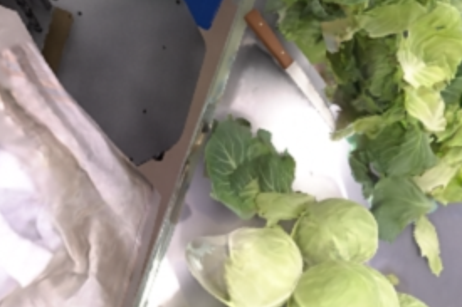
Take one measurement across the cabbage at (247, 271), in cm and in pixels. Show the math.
Real size ≈ 14.2 cm
Endpoints: (200, 282), (302, 260)
Size in pixels = √((302 − 200)² + (282 − 260)²) = 104 px
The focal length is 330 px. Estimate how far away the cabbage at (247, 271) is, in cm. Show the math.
Distance from the camera = focal length × real size ÷ size in pixels = 330 × 14.2 ÷ 104 = 45.1 cm
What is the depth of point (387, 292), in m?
0.500
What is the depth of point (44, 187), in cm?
48.8
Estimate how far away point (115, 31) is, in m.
0.910
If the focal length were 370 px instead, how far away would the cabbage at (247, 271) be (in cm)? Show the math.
Distance from the camera = focal length × real size ÷ size in pixels = 370 × 14.2 ÷ 104 = 50.5 cm
